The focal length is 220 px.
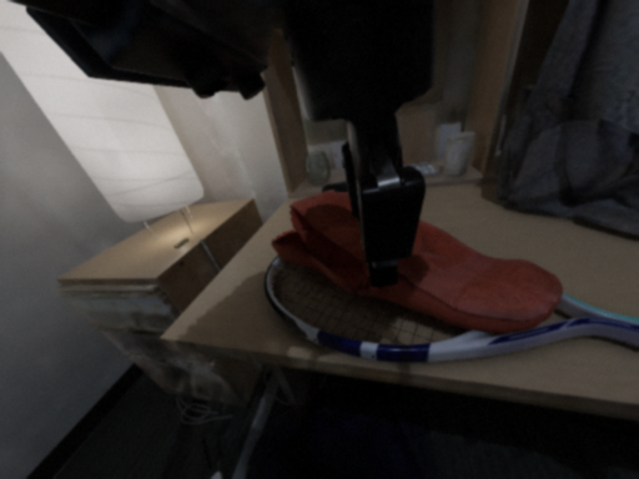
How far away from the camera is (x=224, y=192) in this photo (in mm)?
1181

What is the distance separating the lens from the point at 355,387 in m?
0.86

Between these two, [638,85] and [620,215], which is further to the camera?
[620,215]

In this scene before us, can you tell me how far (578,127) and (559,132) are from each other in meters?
0.03

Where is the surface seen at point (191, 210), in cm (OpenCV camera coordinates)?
(-60.0, -13.7, 103.1)

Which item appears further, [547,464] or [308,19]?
[547,464]

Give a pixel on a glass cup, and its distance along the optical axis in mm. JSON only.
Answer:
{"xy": [322, 171], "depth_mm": 747}

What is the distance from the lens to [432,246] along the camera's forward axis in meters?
0.33

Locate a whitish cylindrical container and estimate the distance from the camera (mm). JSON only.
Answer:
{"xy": [454, 160], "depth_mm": 620}

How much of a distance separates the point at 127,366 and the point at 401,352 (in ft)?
4.58

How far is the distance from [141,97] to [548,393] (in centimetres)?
91.1

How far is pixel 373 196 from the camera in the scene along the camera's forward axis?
94 millimetres

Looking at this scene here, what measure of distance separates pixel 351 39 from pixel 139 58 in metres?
0.08

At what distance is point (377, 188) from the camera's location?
0.307ft

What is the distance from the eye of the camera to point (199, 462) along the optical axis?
0.79m

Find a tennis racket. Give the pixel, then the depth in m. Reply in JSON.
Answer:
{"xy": [479, 344], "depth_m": 0.217}

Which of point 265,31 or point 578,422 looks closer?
point 265,31

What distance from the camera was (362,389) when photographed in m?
0.84

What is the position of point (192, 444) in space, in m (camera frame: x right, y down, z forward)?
(-0.479, 0.777, 0.832)

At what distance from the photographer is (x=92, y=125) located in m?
0.52
